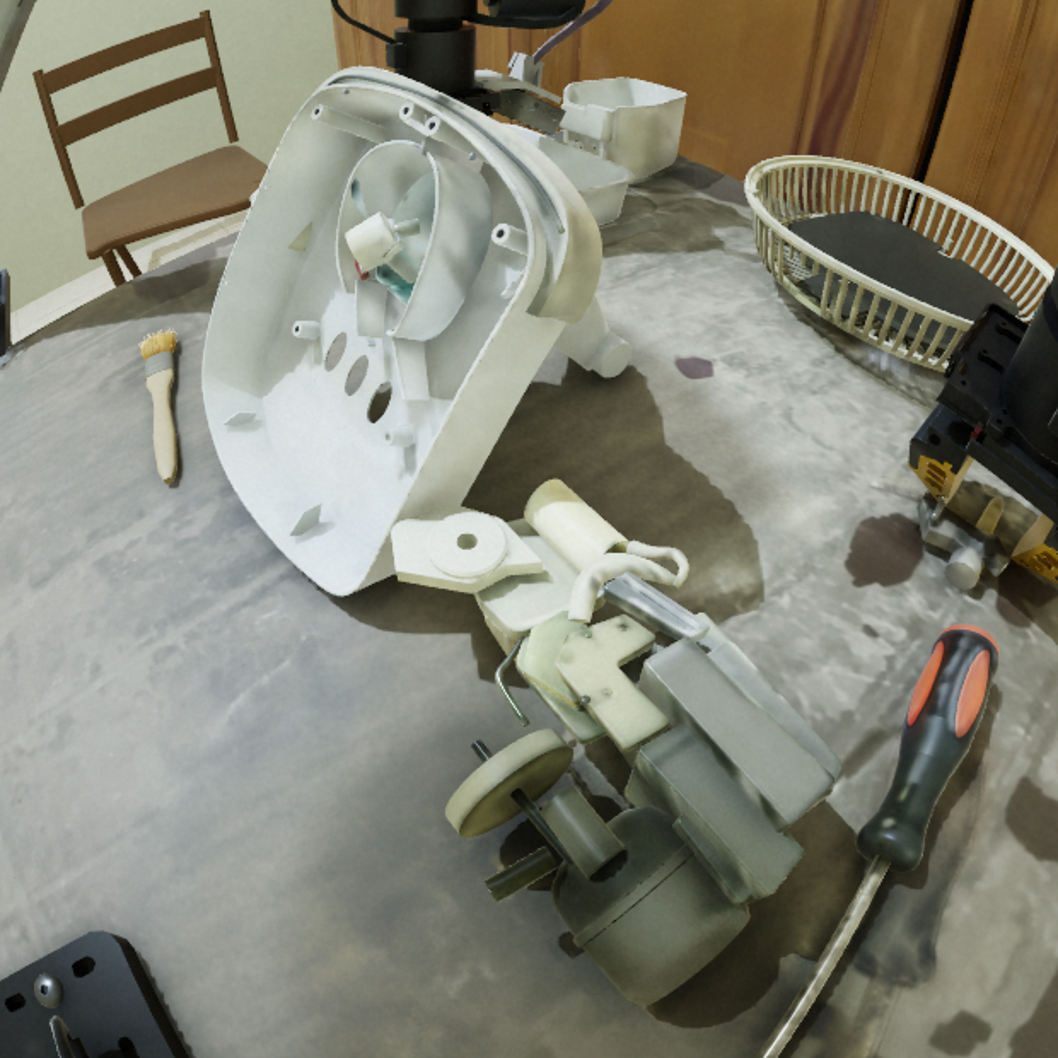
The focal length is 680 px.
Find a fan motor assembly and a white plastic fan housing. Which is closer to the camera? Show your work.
Fan motor assembly: at (732, 840), depth ≈ 15.4 cm
White plastic fan housing: at (456, 234), depth ≈ 21.1 cm
Comparison: 15.4 < 21.1
Closer to the camera: fan motor assembly
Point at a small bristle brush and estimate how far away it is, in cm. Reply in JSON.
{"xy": [154, 360], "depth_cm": 34.8}
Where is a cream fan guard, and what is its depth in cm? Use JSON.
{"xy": [765, 168], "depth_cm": 40.6}
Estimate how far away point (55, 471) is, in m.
0.31
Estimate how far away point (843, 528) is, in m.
0.29
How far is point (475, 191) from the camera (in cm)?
21.4
